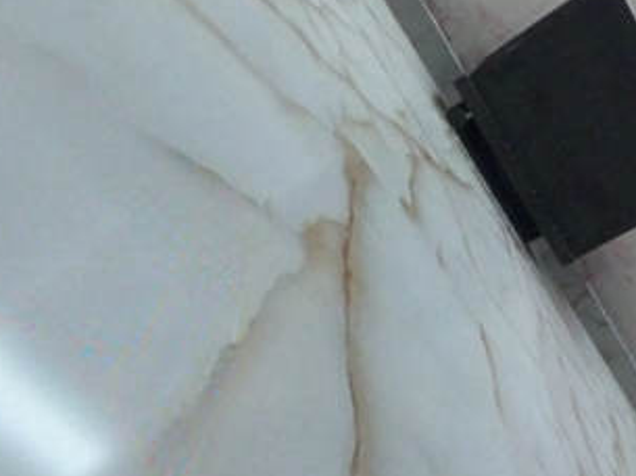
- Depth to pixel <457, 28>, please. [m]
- Estimated at 1.304 m.
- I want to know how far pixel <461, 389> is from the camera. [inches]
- 9.9 in or so.
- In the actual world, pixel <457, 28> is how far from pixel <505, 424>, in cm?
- Roughly 133.6 cm.
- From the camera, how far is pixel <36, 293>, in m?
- Its depth is about 0.111 m.
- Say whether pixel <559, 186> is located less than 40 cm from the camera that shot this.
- No.
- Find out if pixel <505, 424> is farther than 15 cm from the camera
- Yes.
